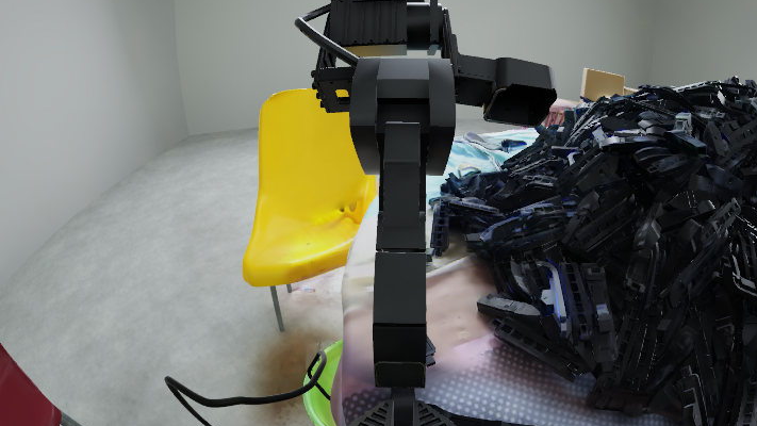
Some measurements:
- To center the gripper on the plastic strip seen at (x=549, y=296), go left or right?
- Right.
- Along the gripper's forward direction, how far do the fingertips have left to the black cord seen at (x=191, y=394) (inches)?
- 0.6 in.
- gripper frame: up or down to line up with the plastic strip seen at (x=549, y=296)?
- Up.
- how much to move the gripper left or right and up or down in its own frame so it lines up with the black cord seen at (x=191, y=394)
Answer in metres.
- Left by 0.138 m, down by 0.016 m.
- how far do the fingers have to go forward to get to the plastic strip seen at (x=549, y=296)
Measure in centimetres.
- 7.3 cm.
